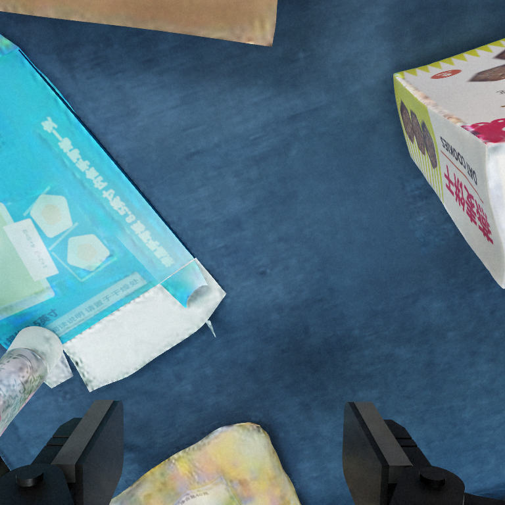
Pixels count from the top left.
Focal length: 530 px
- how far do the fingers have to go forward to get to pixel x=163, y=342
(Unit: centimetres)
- 20.8 cm
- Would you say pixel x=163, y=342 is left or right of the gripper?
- left
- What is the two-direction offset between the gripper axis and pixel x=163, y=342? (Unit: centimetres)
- left: 4.9 cm, then down: 3.5 cm
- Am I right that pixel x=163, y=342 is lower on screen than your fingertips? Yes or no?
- no
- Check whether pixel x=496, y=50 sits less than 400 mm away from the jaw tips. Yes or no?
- yes
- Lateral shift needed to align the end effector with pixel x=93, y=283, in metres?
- left: 0.094 m
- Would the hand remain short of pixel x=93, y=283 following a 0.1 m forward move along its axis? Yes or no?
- yes
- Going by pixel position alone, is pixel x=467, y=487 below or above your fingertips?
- below
